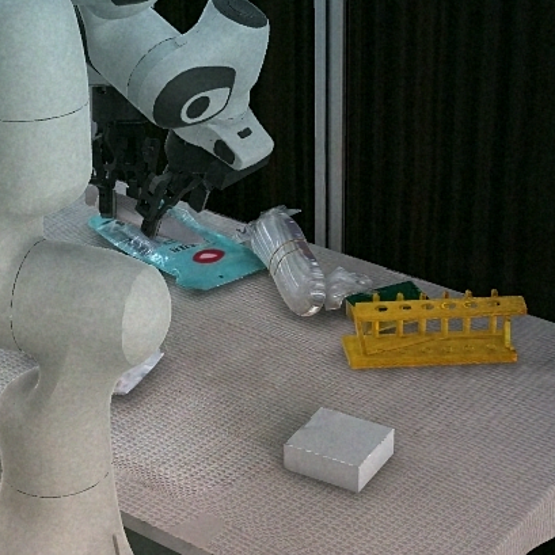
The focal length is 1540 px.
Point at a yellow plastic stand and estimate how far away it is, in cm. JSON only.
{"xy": [380, 346], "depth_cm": 198.4}
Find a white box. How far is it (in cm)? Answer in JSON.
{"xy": [341, 437], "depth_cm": 176.8}
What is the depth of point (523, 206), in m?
2.215
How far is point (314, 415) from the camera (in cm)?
180.9
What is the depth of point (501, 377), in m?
1.931
